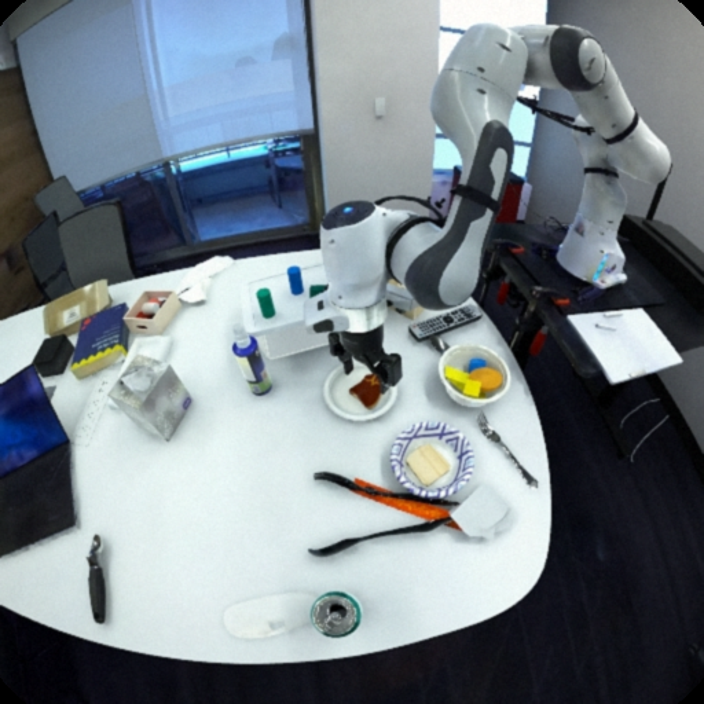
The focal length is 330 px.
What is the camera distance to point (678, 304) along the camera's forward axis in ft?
2.15

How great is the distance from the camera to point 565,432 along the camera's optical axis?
1.36 m

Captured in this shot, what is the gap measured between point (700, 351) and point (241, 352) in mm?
2146

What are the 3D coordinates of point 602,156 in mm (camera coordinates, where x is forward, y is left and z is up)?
(472, -534, 417)

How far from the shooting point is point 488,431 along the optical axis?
1.999 feet

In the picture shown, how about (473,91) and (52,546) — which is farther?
(52,546)

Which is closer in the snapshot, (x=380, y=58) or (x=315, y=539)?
(x=315, y=539)

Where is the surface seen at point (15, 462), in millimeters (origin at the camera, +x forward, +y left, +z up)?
(513, 891, -293)

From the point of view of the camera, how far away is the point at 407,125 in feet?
5.43

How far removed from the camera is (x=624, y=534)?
0.97 metres

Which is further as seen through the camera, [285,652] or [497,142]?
[285,652]

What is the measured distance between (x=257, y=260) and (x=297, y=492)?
0.79 m

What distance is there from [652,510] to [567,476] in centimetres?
56.8

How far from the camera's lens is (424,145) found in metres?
1.76

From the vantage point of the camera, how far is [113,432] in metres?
0.63

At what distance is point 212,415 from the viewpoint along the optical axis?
661 mm

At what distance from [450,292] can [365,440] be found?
0.35 metres

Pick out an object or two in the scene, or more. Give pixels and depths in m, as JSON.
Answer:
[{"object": "green soda can", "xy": [334, 608], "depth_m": 0.402}, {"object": "patterned paper bowl", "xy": [439, 435], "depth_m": 0.593}, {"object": "gray tissue box", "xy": [157, 415], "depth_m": 0.573}]
